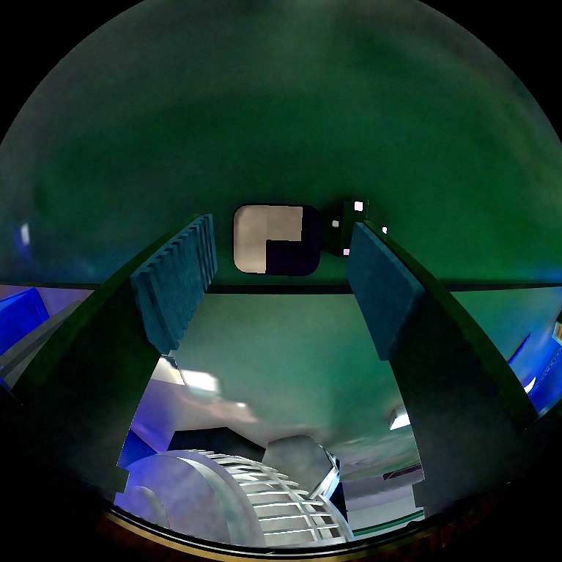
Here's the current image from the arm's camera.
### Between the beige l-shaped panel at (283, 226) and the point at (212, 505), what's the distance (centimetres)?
15.4 centimeters

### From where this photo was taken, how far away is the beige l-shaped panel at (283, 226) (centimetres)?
10.1 centimeters

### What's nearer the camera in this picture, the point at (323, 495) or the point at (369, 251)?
The point at (369, 251)

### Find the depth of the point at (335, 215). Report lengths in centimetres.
9.7 centimeters

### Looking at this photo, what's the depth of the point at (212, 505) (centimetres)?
6.4 centimeters

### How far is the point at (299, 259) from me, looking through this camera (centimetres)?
10.6 centimeters

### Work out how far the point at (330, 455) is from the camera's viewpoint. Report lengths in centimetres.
14.0 centimeters

